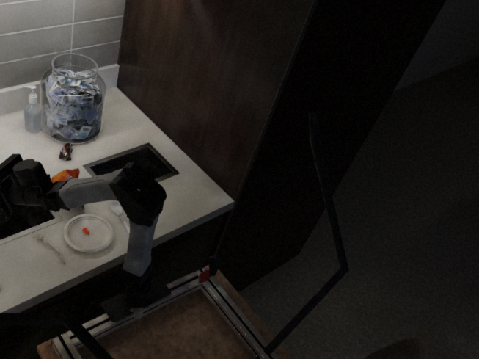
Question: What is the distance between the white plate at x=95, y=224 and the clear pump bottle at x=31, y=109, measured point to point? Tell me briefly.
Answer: Around 49 centimeters, point to point.

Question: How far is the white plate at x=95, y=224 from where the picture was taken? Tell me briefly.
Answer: About 161 centimeters.

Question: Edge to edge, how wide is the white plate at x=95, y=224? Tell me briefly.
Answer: 15 centimeters wide.

